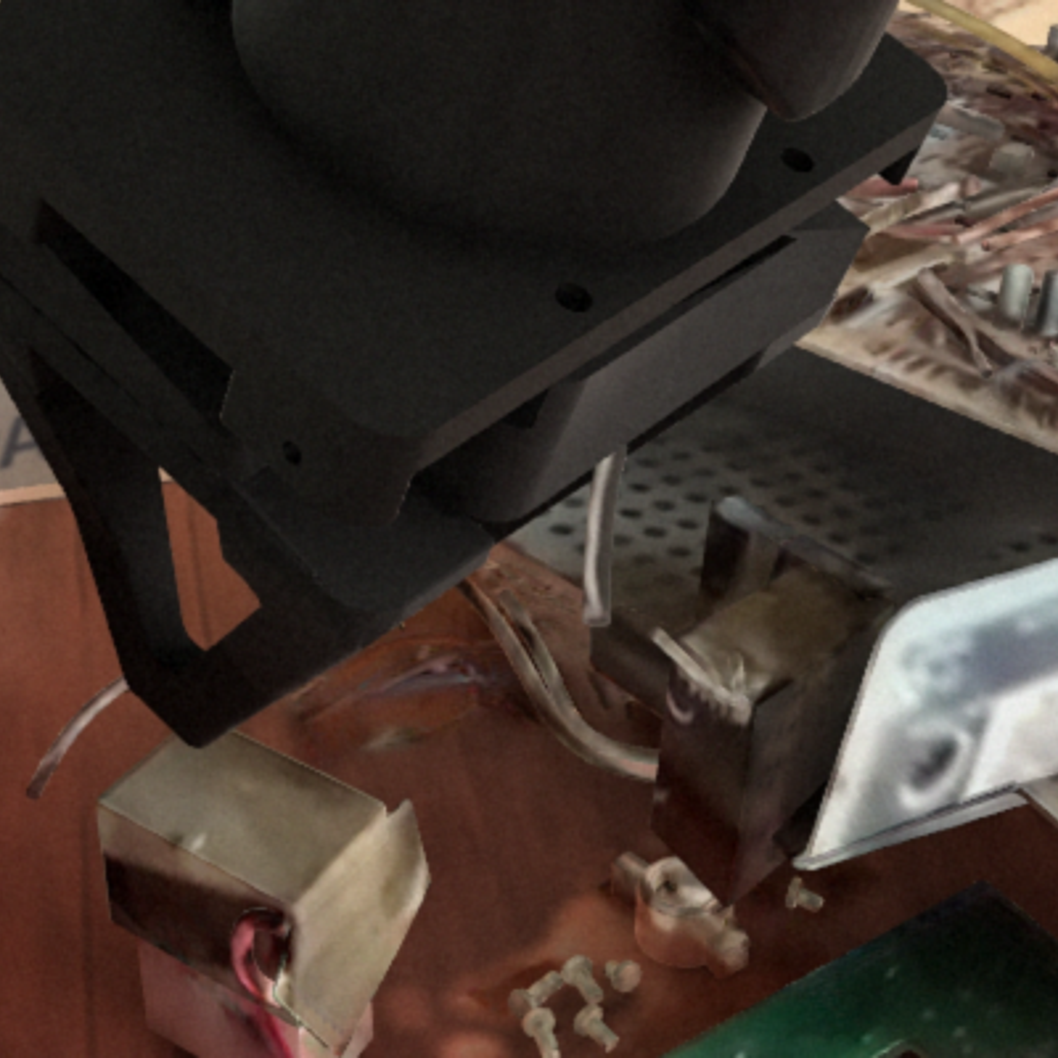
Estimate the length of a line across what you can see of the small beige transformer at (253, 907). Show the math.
Real size: about 4.9 cm
Edges: (101, 849), (392, 960)
Size in pixels = sqrt((392 - 101)^2 + (960 - 849)^2) = 311 px
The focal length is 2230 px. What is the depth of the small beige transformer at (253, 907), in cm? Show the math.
Depth = focal length * real size / size in pixels = 2230 * 4.9 / 311 = 35.1 cm
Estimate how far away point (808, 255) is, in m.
0.264
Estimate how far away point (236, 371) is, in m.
0.207
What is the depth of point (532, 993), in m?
0.371
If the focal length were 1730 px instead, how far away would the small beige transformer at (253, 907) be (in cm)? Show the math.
Depth = focal length * real size / size in pixels = 1730 * 4.9 / 311 = 27.3 cm
